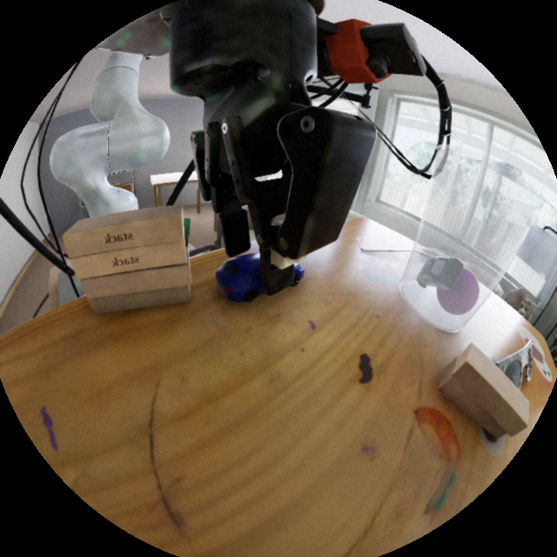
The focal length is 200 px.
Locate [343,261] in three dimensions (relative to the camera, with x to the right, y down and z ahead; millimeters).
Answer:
(70, -18, 211)

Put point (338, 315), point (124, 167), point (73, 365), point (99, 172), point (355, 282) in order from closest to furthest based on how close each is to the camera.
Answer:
point (73, 365), point (338, 315), point (355, 282), point (99, 172), point (124, 167)

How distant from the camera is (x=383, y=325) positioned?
0.136 metres

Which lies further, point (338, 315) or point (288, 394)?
point (338, 315)

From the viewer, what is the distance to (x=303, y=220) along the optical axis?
0.219 ft

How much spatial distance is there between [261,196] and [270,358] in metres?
0.081

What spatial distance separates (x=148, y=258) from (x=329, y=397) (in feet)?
0.399

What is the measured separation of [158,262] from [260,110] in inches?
3.68

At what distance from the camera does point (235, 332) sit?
0.114m

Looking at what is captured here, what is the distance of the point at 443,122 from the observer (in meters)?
0.082

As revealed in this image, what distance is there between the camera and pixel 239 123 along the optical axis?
0.070 meters

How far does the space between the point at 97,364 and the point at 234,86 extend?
0.510 ft

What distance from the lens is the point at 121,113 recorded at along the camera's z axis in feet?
0.662

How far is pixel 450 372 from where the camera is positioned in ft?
0.287

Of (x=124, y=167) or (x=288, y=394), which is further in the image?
(x=124, y=167)

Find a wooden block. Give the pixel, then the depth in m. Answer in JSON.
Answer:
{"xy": [472, 364], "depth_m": 0.071}

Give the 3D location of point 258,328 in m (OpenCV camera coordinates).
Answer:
(-0.012, 0.030, 0.120)

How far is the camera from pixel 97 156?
20.0cm

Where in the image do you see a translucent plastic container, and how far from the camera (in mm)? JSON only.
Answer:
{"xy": [445, 292], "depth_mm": 121}
